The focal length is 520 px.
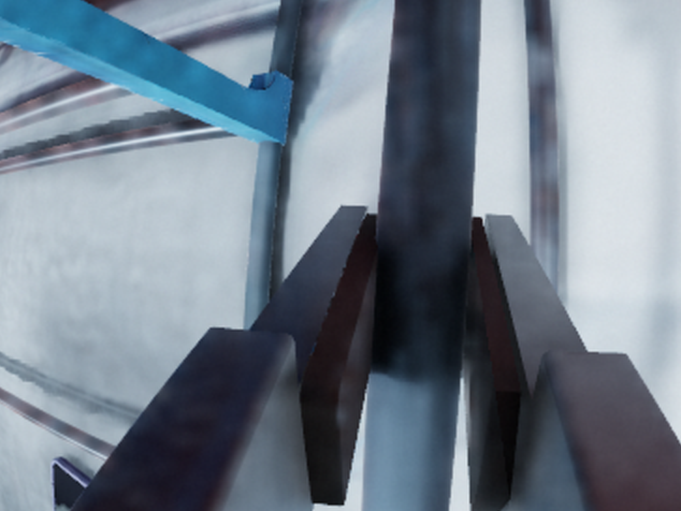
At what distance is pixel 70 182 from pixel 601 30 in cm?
37.2

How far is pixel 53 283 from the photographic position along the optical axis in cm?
36.7

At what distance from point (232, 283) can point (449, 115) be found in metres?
0.23

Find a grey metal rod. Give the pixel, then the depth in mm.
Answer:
[549, 113], 196 mm

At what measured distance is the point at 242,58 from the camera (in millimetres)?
290

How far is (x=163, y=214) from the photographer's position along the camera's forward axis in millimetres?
312

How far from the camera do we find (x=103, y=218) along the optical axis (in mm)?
340

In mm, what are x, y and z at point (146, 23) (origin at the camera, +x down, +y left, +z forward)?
(-171, 149, 345)

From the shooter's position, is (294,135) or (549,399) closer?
(549,399)

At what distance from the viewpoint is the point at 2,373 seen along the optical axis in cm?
41.4

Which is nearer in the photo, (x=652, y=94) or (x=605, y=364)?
(x=605, y=364)

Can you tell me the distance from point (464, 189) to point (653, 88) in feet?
0.60

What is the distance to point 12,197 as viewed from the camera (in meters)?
0.42

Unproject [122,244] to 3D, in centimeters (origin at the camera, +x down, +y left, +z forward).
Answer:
(-0.8, 14.7, 32.8)

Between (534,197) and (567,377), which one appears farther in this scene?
(534,197)

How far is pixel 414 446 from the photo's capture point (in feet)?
0.20

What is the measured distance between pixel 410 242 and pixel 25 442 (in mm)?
477

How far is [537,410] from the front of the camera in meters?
0.03
